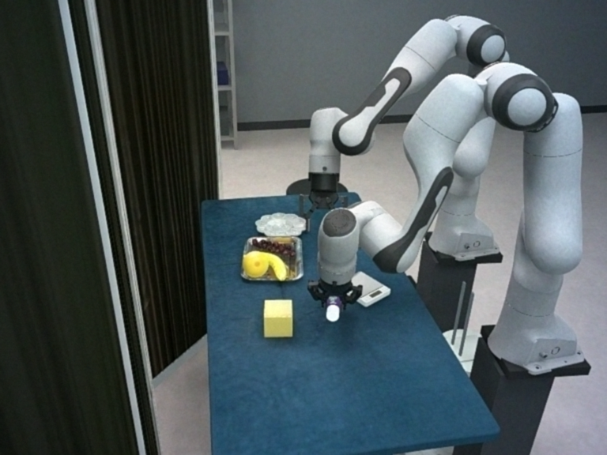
Of the yellow block at (278, 326) and the surface at (248, 229), which one is farther from the camera? Use a full sentence.

Of the surface at (248, 229) and the yellow block at (278, 326), the more distant from the viewpoint is the surface at (248, 229).

Of the yellow banana at (281, 276) and the white flower-shaped plate at (271, 228), which one is farther from the camera? Use a full sentence.

Of the white flower-shaped plate at (271, 228) and the yellow banana at (281, 276), the more distant from the viewpoint is the white flower-shaped plate.

Of the surface at (103, 328) and the surface at (126, 5), which one is farther from the camera? Use a full sentence.

Of the surface at (126, 5) and the surface at (103, 328), the more distant from the viewpoint is the surface at (126, 5).

